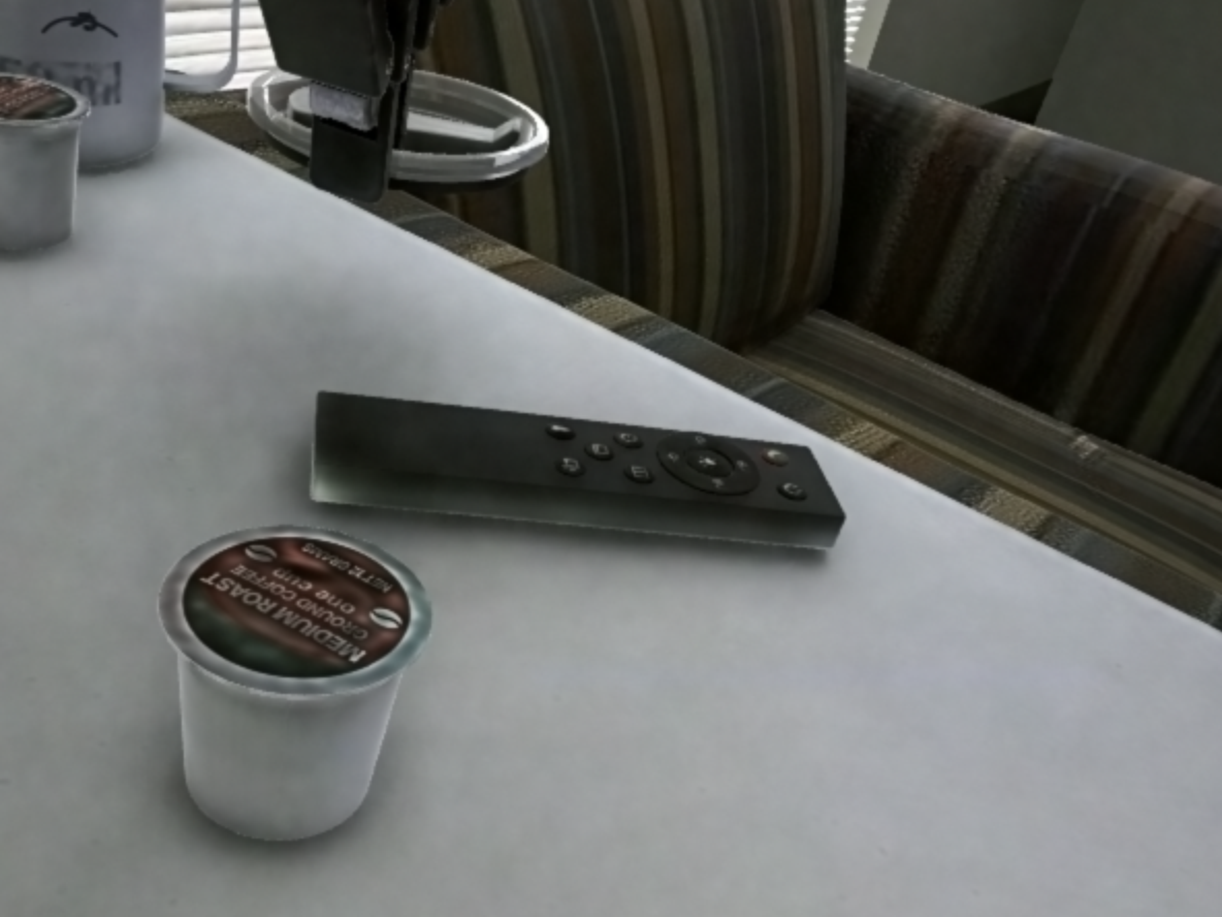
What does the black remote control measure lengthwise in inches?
Measured end to end, the black remote control is approximately 5.9 inches.
